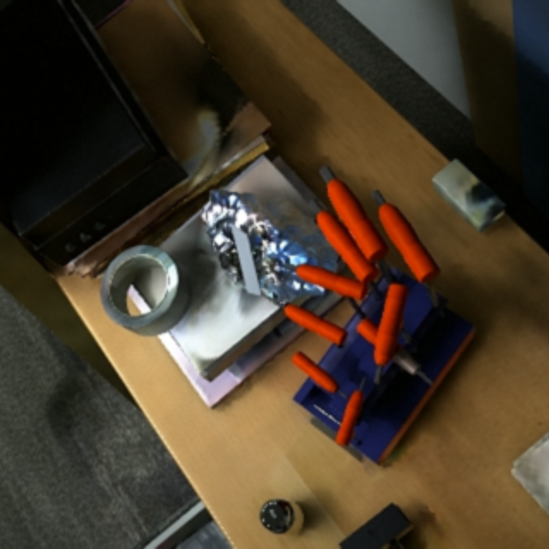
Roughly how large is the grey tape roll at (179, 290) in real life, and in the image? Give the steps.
Real span ≈ 11.2 cm
Edges: (108, 265), (183, 315)
Span in the image = √((183 - 108)² + (315 - 265)²) = 90 px
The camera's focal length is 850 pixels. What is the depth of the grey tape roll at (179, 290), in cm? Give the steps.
Depth = focal length × real span / span in the image = 850 × 11.2 / 90 = 105.8 cm
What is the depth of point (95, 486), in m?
2.120
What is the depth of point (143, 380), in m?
1.121
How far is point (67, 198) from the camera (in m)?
1.016
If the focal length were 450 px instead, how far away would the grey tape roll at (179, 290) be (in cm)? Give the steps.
Depth = focal length × real span / span in the image = 450 × 11.2 / 90 = 56.0 cm
